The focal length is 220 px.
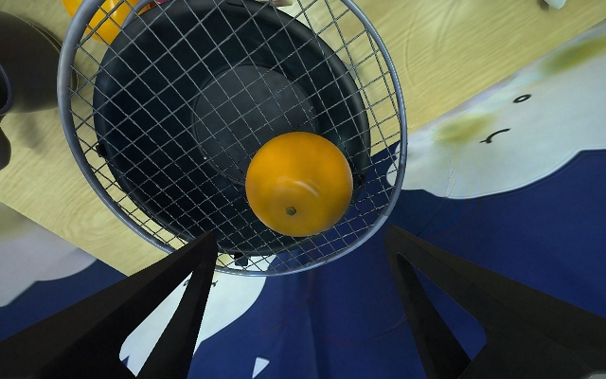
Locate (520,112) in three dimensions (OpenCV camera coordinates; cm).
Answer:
(25.8, -9.1, 26.1)

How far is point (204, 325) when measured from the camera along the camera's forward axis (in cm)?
34.2

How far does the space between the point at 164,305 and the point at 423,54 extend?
1.953 ft

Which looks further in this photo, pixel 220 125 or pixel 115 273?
pixel 115 273

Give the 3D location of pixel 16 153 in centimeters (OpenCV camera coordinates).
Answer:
(-45.5, -5.6, 35.0)

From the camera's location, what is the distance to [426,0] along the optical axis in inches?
10.55

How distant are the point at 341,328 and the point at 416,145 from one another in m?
0.274

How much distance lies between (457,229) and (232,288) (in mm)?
341

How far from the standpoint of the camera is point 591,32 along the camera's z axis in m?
0.285

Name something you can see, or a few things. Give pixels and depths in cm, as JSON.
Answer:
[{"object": "orange mandarin", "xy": [302, 181], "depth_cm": 12.4}, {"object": "round wire grill", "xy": [72, 136], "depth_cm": 16.5}]

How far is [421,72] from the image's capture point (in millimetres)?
308

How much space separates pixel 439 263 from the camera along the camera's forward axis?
7.4cm

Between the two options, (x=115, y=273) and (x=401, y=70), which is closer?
(x=401, y=70)

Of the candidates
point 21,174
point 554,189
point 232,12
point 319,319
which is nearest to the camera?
point 232,12

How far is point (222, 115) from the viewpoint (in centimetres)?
26.0

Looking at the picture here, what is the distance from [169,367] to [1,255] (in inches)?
20.95

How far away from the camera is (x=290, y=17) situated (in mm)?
140

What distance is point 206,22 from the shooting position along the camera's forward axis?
0.490ft
